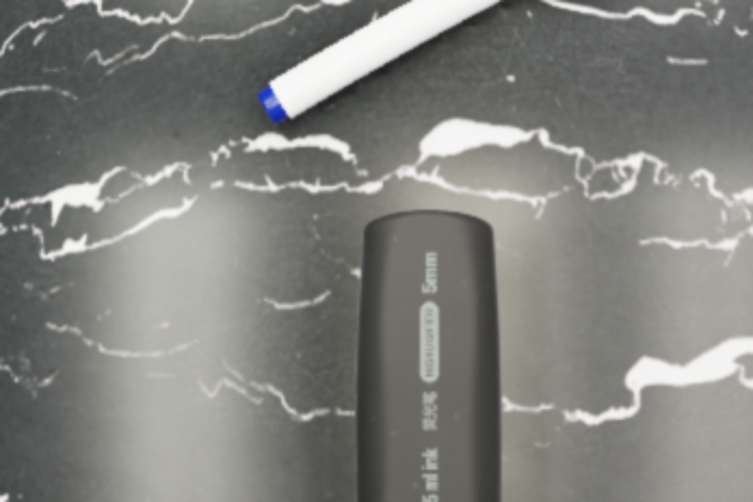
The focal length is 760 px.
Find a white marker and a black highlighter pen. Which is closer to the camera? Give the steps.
White marker: at (397, 33), depth ≈ 17.2 cm
Black highlighter pen: at (423, 353), depth ≈ 13.2 cm
Compare the depths: 13.2 < 17.2
Answer: black highlighter pen
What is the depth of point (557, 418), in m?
0.18
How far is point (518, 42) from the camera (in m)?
0.18
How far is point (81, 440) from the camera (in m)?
0.17
